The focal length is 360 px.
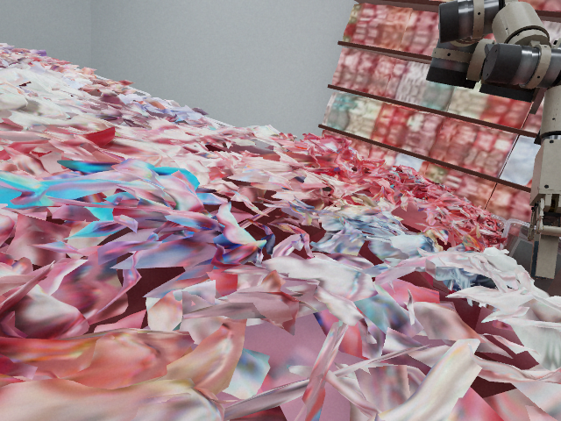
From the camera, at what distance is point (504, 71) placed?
0.549 metres

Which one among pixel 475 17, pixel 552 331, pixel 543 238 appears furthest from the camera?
pixel 475 17

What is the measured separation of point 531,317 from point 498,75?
1.396 ft

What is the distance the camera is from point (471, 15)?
71.6 cm

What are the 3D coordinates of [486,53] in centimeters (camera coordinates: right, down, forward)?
(34.4, -26.0, 59.3)

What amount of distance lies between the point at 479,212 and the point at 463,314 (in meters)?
0.258

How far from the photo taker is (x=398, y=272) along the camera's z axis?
0.305 m

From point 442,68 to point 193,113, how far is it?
2.356 ft

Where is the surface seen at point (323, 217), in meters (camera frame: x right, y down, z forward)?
(0.049, 0.009, 0.408)

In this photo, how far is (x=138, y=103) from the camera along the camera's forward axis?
960 millimetres

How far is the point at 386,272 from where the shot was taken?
30.0 centimetres

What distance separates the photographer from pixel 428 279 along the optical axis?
479 mm

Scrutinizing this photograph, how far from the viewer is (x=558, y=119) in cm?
52.5

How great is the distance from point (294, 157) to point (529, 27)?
1.451 ft

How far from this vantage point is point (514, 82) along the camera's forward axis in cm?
56.1

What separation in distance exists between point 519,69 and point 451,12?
0.860ft

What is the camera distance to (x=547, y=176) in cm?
50.1

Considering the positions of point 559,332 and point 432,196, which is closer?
point 559,332

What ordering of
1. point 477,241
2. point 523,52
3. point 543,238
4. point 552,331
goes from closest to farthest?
point 552,331 < point 477,241 < point 543,238 < point 523,52

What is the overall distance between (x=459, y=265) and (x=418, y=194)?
25.9 centimetres

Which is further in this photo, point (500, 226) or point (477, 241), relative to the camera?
point (500, 226)

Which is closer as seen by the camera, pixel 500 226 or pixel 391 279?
pixel 391 279

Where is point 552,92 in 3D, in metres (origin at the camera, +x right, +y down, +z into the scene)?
(0.413, -0.178, 0.540)
